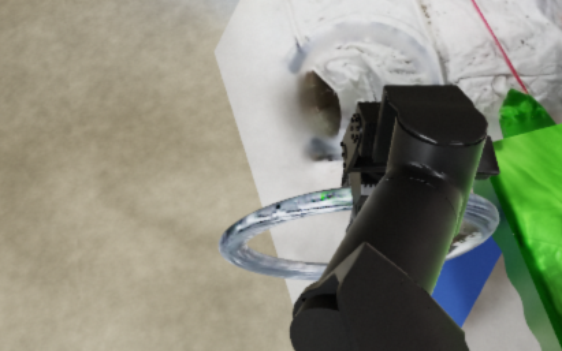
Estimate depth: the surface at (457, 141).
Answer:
~18.3 inches
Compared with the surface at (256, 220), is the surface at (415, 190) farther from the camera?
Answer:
no
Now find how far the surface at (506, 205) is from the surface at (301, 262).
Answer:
~15.3 inches
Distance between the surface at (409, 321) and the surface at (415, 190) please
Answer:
~6.1 inches
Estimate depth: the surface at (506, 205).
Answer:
~41.8 inches
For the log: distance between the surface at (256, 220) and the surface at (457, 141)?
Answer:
~16.8 inches
